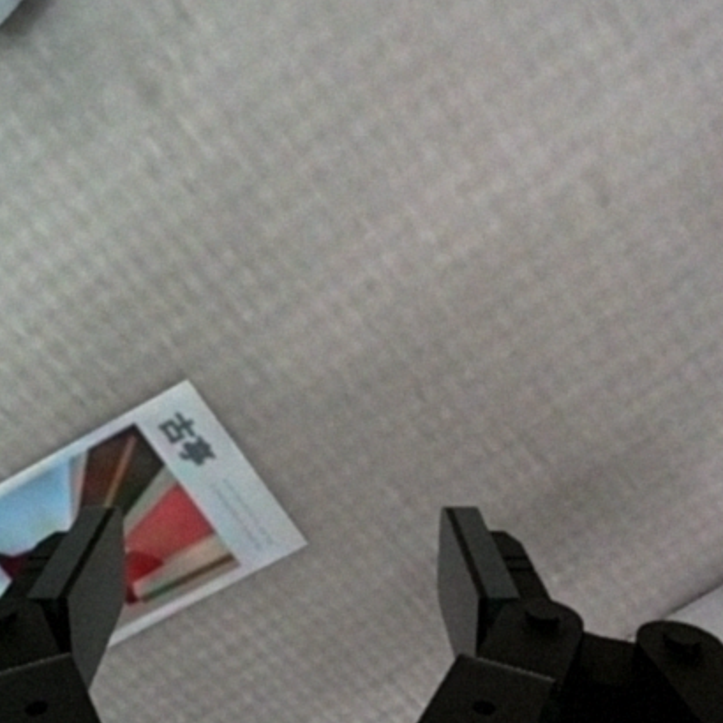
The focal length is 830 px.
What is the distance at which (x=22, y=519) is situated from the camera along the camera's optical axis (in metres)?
0.34

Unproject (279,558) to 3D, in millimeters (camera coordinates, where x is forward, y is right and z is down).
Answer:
(362, -36, 86)

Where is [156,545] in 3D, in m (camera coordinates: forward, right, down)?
(0.351, -0.088, 0.079)

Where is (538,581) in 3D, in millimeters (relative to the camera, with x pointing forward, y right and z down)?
(146, 30, 38)

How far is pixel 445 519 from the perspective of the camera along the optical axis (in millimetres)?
163

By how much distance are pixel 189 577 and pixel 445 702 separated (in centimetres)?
28.1

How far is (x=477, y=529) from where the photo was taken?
15.5cm

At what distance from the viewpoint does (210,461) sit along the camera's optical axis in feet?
1.11

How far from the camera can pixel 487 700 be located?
9.9 centimetres

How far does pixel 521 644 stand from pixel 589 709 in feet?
0.05

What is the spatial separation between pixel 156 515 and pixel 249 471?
0.04m

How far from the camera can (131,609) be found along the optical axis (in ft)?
1.19

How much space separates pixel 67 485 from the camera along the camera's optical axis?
33.5 cm

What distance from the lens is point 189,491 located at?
34.2 cm

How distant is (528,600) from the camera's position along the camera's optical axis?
0.427ft

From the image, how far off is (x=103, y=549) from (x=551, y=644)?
8.0 cm
